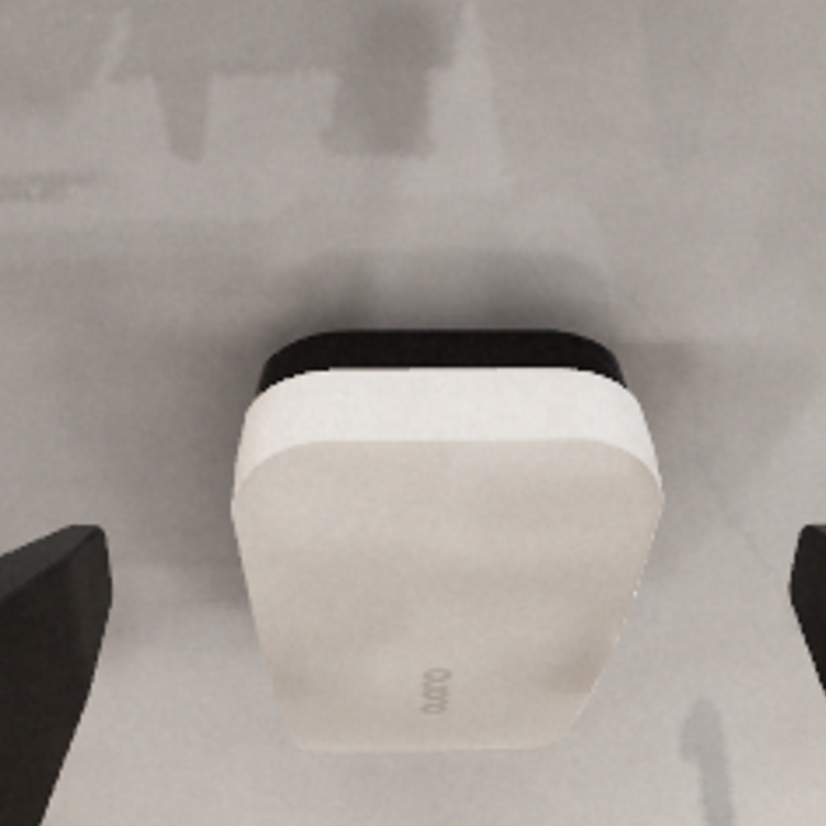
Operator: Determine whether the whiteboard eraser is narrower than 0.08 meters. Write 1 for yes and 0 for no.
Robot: 1
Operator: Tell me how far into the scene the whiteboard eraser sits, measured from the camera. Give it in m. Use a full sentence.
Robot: The depth of the whiteboard eraser is 0.119 meters.
